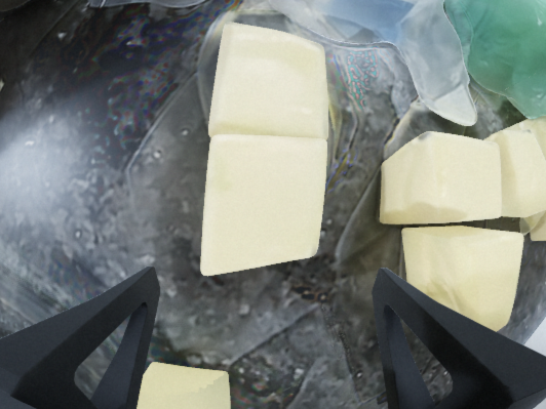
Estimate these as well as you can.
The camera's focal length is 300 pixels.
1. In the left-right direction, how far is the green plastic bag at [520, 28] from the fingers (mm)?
Right 215 mm.
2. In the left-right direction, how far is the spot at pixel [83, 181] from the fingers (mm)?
Left 158 mm.
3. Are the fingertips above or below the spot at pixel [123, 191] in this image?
Below.
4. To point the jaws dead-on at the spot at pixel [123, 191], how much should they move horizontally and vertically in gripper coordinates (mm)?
Left 119 mm, then down 19 mm.
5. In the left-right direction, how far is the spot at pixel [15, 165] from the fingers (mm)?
Left 239 mm.
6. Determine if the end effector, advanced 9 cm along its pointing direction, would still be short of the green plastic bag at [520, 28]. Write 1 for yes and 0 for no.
1
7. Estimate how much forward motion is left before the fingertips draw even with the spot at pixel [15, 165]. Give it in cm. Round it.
11 cm.
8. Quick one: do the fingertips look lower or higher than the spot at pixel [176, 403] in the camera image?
Higher.
